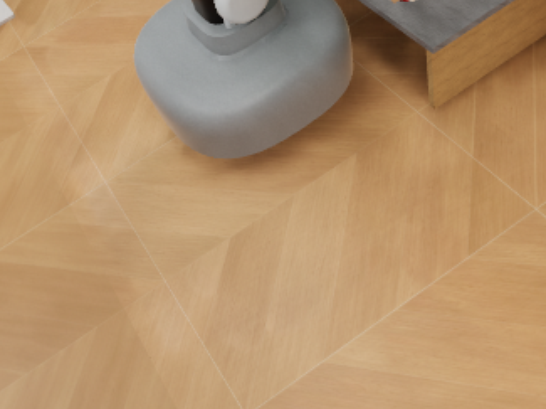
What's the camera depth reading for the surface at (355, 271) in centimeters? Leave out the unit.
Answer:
163
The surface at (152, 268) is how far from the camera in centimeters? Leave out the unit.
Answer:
175
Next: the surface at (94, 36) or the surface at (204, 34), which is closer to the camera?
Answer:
surface at (204, 34)
